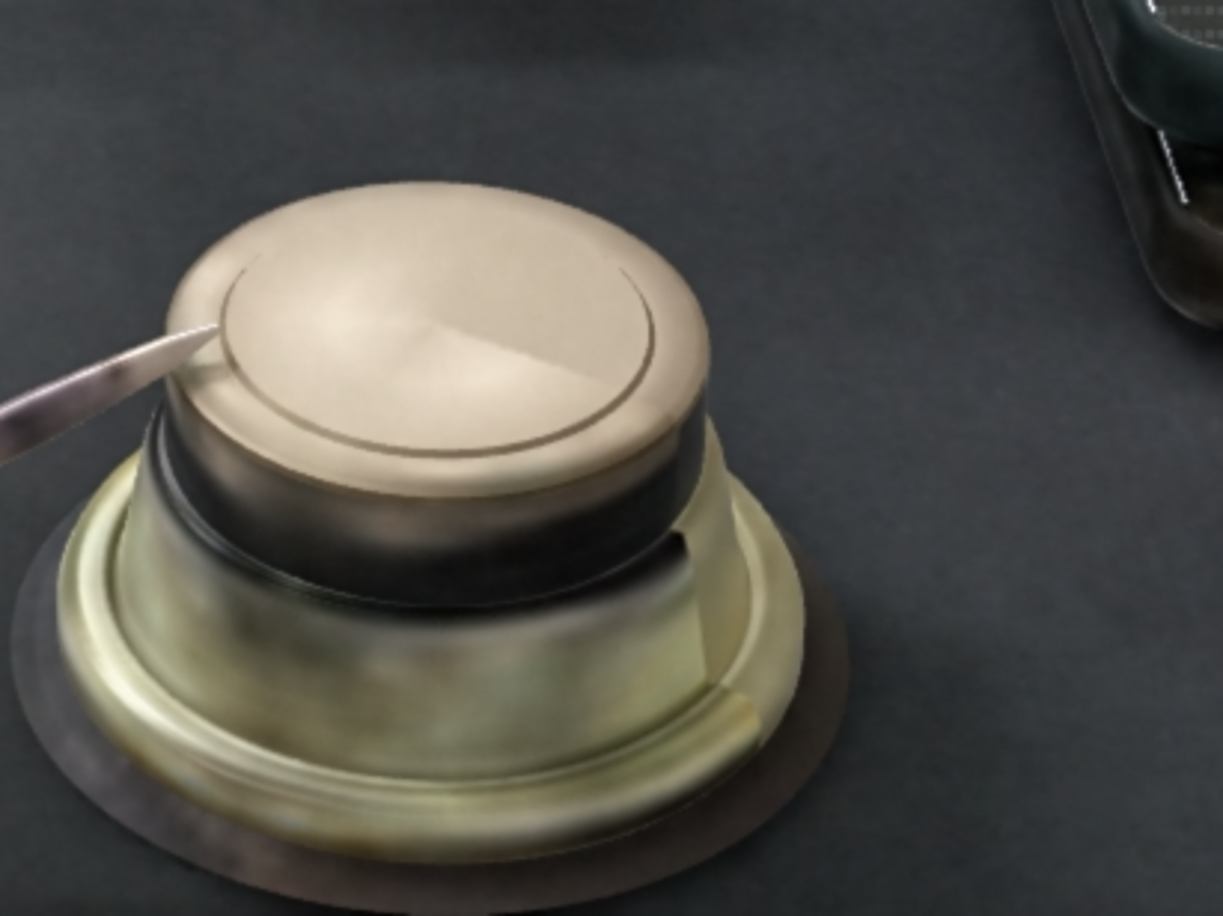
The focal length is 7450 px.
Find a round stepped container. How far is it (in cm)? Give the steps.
Pixel: (432, 587)
Edges: (155, 413), (818, 765)
Apparent span = √((818 − 155)² + (765 − 413)²) = 751 px
Real span ≈ 5.6 cm
Distance = focal length × real span / apparent span = 7450 × 5.6 / 751 = 55.6 cm
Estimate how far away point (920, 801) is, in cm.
54.7
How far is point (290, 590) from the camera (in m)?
0.540
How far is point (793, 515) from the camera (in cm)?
57.7
